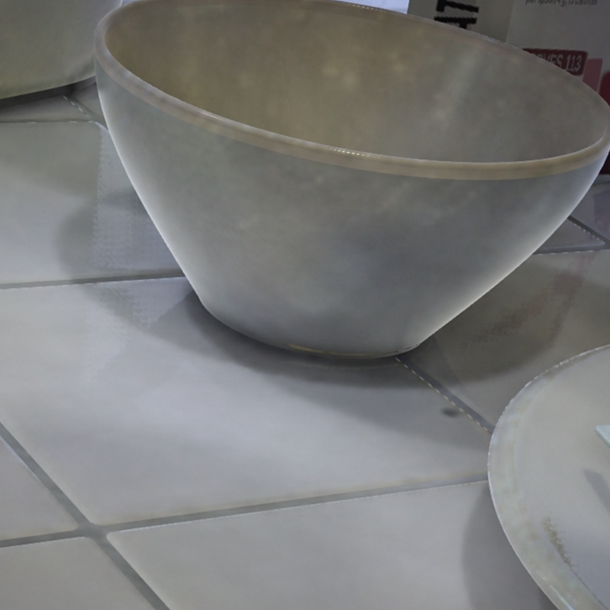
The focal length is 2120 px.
farther from viewpoint point (x=171, y=324) vs point (x=80, y=530): point (x=171, y=324)
point (x=526, y=234) depth: 48.0 cm
depth to the bowl at (x=348, y=142): 56.2 cm
